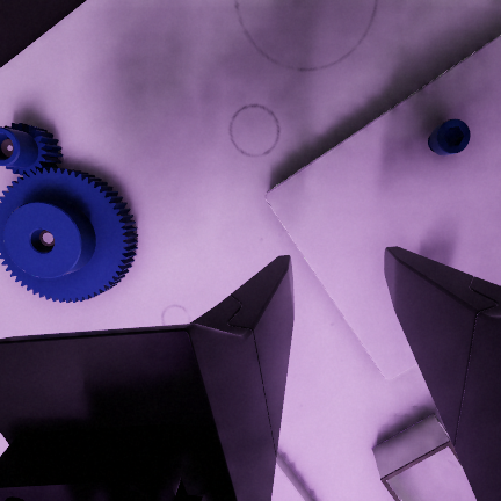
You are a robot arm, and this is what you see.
wrist-cam fingertip alignment to the large blue gear at (40,198) = 0.129 metres left, 0.010 metres up
gripper translation to the blue gear at (40,155) = 0.127 metres left, 0.028 metres up, 0.050 metres forward
the small blue bolt offset above or below gripper aim (wrist camera) = 0.035 metres up
the spot at (348,130) distance from fingertips = 0.074 metres
sideways and up-down gripper shift to the spot at (413,421) = 0.048 metres right, 0.106 metres down
L/R of the small blue bolt w.r.t. gripper = right
end effector approach offset of the large blue gear at (40,198) = 0.046 metres
